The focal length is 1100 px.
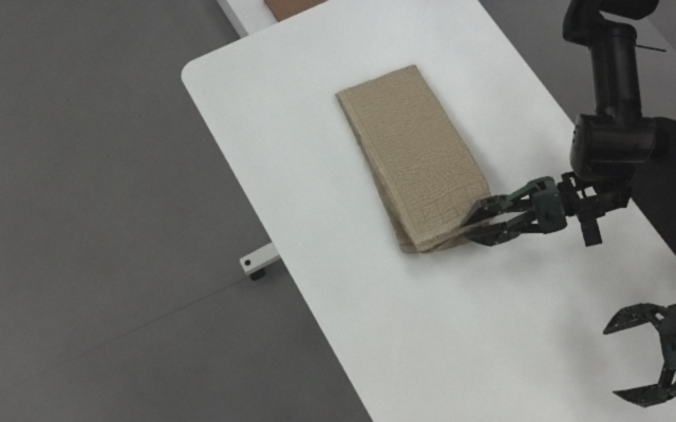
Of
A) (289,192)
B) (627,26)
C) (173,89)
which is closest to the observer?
(627,26)

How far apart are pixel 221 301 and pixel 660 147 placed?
1.14 meters

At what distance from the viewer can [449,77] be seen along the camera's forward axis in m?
2.13

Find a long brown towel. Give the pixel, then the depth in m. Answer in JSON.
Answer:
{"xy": [412, 148], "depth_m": 2.013}

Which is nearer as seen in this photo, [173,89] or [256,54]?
[256,54]

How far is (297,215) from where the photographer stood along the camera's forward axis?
78.46 inches

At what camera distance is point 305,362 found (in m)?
2.69

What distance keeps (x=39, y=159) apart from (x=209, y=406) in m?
0.89

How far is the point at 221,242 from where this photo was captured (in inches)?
113.18

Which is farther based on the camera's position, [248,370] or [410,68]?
[248,370]

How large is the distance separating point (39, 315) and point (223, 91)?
3.251 feet

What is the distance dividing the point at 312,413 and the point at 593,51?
3.899 feet

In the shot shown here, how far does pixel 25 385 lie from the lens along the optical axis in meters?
2.71

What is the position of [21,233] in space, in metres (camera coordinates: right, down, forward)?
(-0.843, 0.061, 2.926)

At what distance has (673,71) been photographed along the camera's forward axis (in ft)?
10.00

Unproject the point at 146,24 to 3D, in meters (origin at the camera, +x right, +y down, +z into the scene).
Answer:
(-0.567, -0.552, 3.250)

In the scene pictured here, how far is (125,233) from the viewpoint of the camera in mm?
2906

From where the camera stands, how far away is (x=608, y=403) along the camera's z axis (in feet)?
5.86
